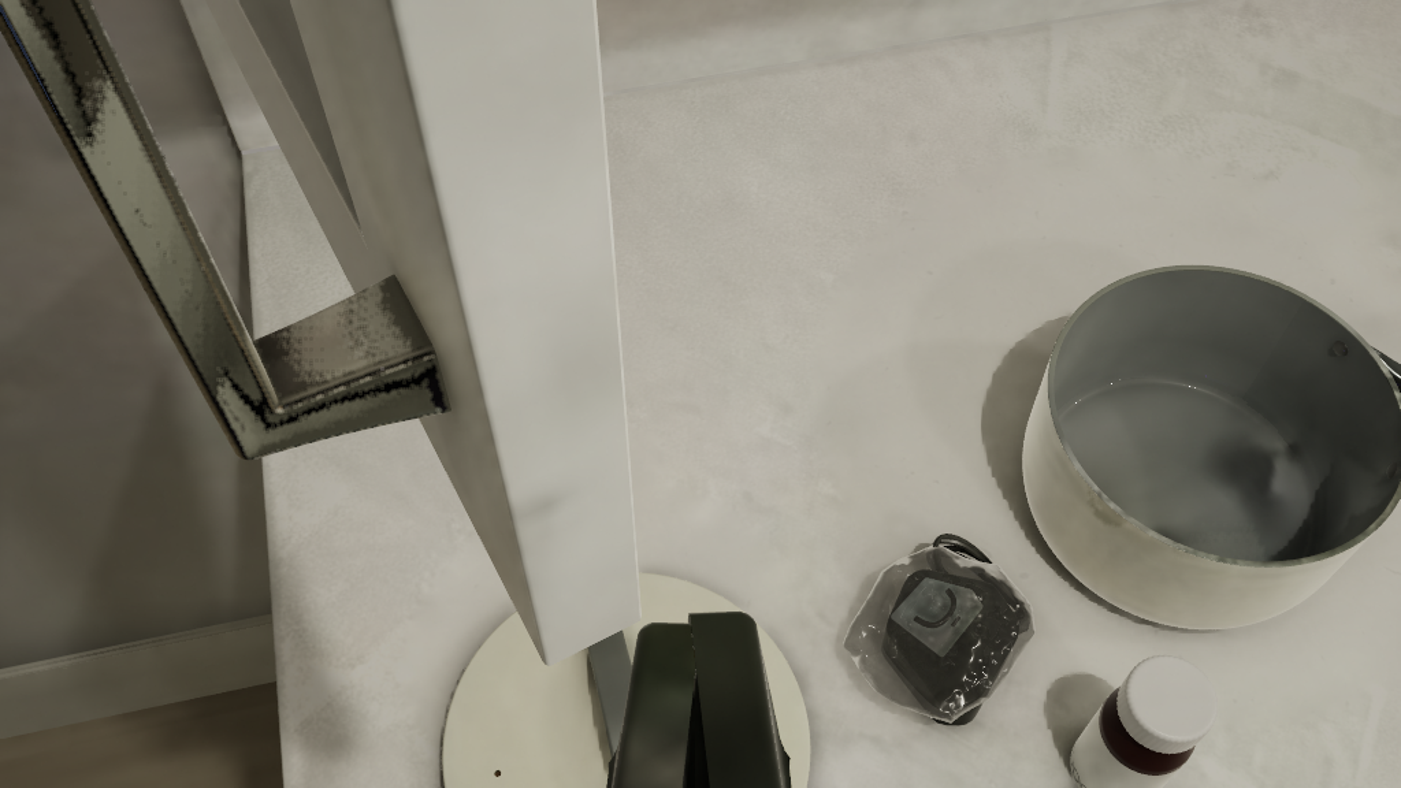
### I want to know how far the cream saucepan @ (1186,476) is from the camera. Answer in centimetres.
85.9 cm.

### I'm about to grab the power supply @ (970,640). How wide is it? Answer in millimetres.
My estimate is 91 mm.

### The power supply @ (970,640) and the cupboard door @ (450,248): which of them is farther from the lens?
The power supply is the more distant one.

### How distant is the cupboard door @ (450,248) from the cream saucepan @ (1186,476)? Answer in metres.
Around 0.793 m, point to point.

